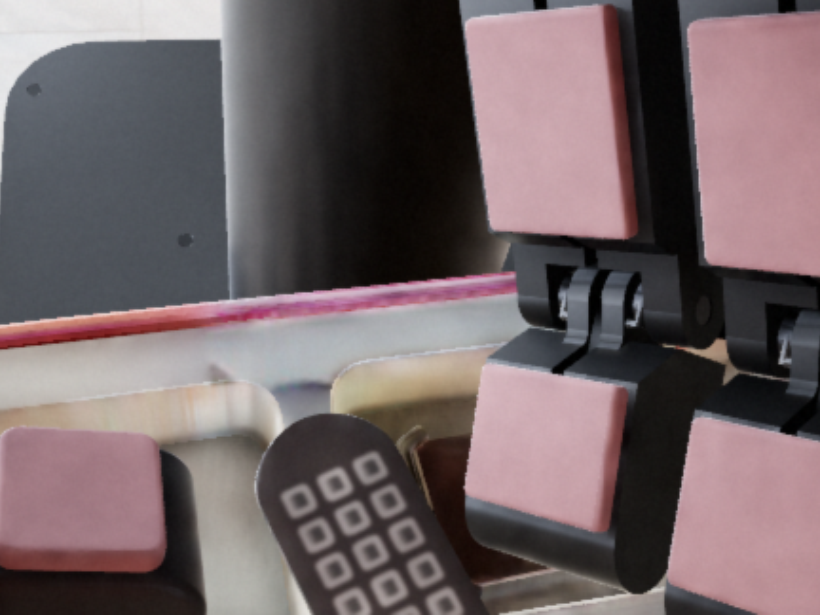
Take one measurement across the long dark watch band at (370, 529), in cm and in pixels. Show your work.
Actual span ≈ 2.4 cm
Edges: (290, 574), (426, 499)
Apparent span = √((426 − 290)² + (574 − 499)²) = 155 px
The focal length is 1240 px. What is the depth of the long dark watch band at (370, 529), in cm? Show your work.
Depth = focal length × actual span / apparent span = 1240 × 2.4 / 155 = 19.2 cm
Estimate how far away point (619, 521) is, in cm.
15.6
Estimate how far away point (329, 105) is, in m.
0.518
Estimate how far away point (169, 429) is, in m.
0.215
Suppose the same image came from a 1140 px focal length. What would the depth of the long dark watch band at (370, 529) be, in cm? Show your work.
Depth = focal length × actual span / apparent span = 1140 × 2.4 / 155 = 17.7 cm
